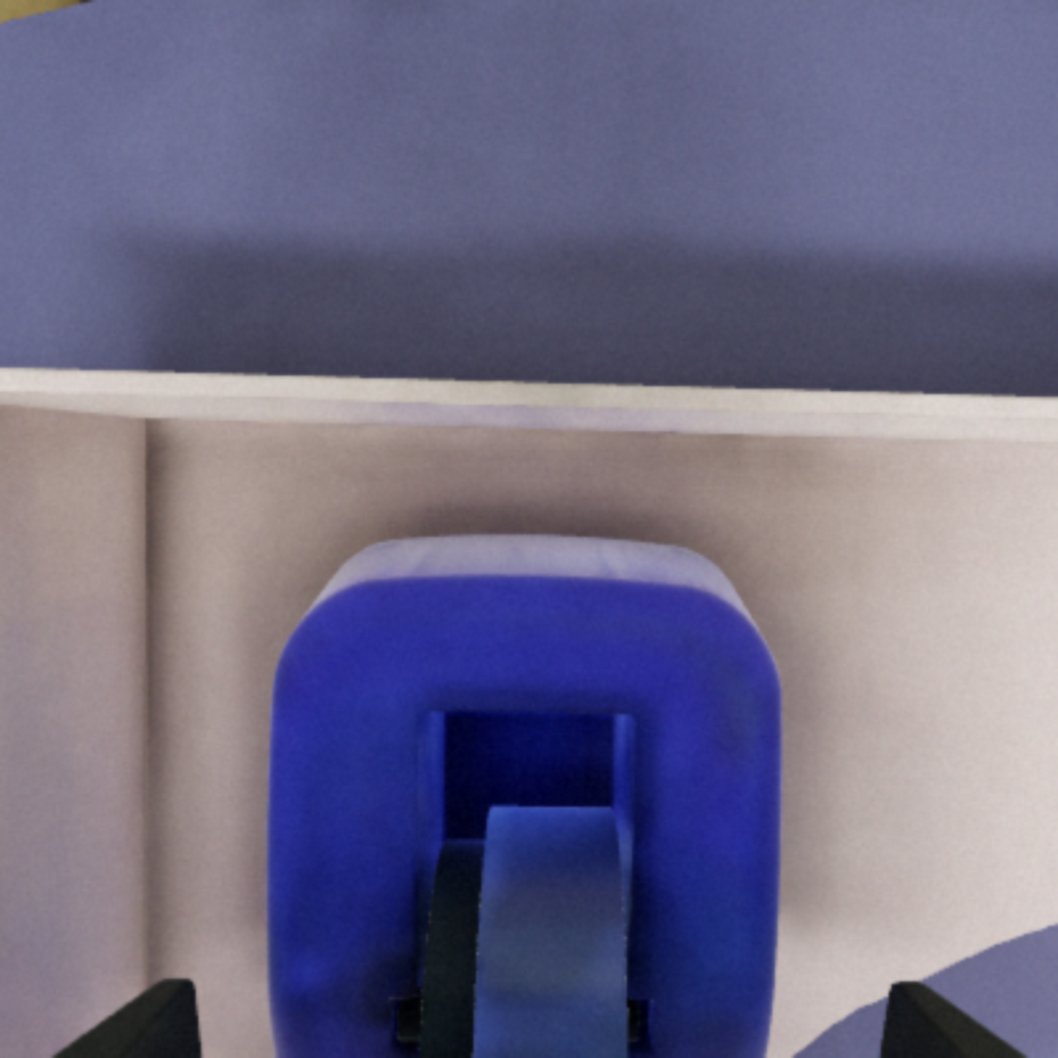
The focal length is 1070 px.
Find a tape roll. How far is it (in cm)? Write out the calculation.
Position in the image: (530, 916)
Edge pixels: (428, 932), (623, 932)
Size in pixels = 623 - 428 = 195 px
Physical size: about 1.8 cm
Distance = focal length * physical size / size in pixels = 1070 * 1.8 / 195 = 9.9 cm
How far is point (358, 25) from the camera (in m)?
0.15
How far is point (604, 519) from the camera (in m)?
0.15
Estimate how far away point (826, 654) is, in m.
0.15
